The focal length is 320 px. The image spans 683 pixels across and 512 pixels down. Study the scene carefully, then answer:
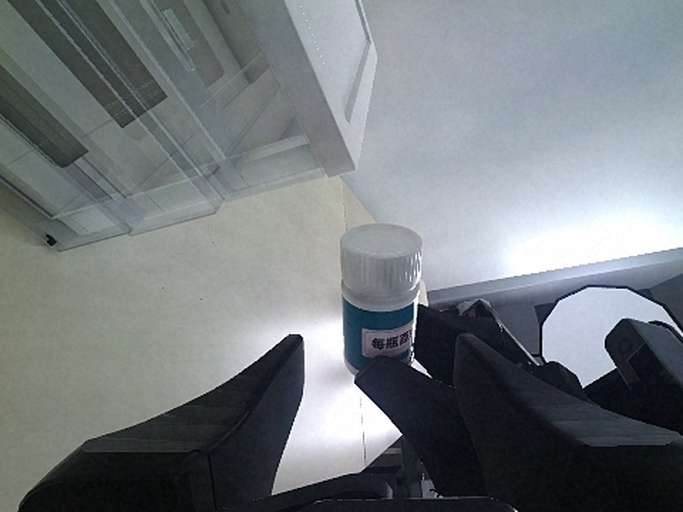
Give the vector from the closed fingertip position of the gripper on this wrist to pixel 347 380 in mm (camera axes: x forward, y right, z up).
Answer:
(558, 3, -222)

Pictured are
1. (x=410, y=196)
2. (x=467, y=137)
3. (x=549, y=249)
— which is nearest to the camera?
(x=467, y=137)

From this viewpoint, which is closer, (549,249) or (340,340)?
(340,340)

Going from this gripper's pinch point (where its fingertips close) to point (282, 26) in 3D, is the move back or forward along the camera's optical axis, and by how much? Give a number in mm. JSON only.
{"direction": "forward", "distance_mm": 23}

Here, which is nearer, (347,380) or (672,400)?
(672,400)

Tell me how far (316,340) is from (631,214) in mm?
1451

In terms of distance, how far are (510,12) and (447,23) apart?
0.100 m

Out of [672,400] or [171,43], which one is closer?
[672,400]

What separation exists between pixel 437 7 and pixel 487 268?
159.0 centimetres

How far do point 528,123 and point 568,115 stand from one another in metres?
0.091

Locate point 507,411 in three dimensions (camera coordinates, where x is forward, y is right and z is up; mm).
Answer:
(71, 39, -37)

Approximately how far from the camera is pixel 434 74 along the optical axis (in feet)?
1.928

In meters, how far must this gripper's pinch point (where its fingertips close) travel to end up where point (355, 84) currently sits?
0.198

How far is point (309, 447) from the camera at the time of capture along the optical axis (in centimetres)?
50.4

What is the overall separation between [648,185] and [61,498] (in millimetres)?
1490

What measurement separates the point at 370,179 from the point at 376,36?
41.4 centimetres

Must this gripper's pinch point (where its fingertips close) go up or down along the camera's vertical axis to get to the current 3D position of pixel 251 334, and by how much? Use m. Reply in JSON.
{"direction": "down", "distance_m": 0.065}

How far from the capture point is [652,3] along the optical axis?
456mm

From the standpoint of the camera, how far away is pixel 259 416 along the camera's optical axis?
0.252ft

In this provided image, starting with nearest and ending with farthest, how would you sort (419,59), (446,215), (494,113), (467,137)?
(419,59), (494,113), (467,137), (446,215)

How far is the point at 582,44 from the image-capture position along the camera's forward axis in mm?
524

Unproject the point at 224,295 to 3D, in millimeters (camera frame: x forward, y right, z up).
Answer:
(410, -136, -47)

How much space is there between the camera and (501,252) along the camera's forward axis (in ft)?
5.139

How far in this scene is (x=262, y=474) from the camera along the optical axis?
8.0 centimetres

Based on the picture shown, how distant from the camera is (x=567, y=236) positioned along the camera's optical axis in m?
1.411

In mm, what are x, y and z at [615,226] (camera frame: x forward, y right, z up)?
(1327, 1275, 136)

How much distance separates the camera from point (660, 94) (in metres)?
0.624
